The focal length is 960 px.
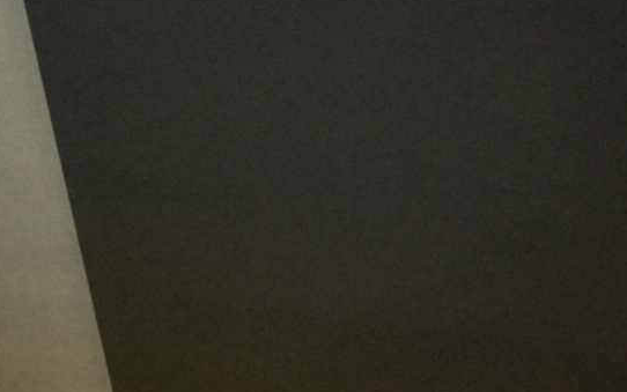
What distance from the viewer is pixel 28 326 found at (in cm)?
58.6

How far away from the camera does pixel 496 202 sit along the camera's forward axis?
427 millimetres

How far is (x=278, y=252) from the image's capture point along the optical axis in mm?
471

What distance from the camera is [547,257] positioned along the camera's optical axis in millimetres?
446

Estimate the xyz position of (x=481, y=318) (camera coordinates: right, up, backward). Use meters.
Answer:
(0.085, -0.062, -0.484)

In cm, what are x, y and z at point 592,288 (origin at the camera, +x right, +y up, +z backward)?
(13.4, -4.4, -45.7)

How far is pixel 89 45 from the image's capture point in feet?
1.304

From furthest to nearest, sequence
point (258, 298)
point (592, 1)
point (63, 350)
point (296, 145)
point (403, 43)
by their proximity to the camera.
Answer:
point (63, 350)
point (258, 298)
point (296, 145)
point (403, 43)
point (592, 1)

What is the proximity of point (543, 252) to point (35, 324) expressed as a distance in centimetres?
31.3

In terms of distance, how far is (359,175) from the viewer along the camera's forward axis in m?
0.427

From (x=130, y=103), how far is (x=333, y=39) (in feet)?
0.320

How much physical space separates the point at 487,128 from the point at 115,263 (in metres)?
0.208

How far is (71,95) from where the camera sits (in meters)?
0.418

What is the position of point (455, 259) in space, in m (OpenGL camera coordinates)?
(0.068, -0.030, -0.456)

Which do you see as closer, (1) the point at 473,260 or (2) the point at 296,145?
(2) the point at 296,145

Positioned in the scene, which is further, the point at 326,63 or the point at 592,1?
the point at 326,63

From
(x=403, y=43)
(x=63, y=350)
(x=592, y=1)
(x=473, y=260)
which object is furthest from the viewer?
(x=63, y=350)

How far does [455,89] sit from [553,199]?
7.4 centimetres

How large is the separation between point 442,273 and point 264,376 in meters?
0.138

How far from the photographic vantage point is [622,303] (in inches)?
18.17

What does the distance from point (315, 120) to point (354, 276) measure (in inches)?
3.95

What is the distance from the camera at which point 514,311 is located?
1.564ft

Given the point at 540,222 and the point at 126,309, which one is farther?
the point at 126,309
